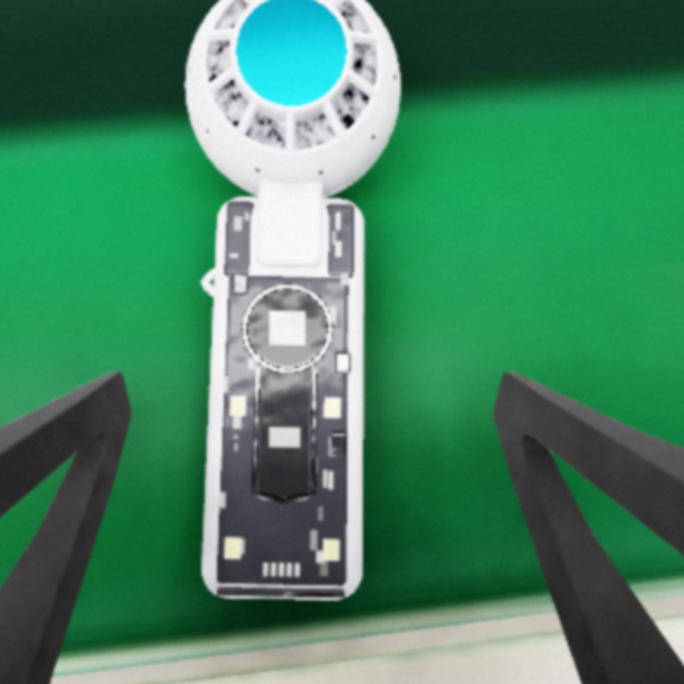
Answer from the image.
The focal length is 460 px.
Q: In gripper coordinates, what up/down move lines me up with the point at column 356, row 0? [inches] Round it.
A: 3in up.
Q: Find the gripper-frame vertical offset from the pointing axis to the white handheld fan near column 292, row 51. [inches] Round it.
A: 3in up.
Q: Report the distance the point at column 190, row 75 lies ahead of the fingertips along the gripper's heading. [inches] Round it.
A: Approximately 2in.
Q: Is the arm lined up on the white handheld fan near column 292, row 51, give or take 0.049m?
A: No.
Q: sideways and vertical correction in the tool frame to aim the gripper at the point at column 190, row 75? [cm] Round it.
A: 3cm to the left, 7cm up.
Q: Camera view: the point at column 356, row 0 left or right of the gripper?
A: Right.
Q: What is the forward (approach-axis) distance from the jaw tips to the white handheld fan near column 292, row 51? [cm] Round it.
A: Approximately 4cm.
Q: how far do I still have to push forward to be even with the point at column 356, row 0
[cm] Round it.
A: Approximately 5cm.
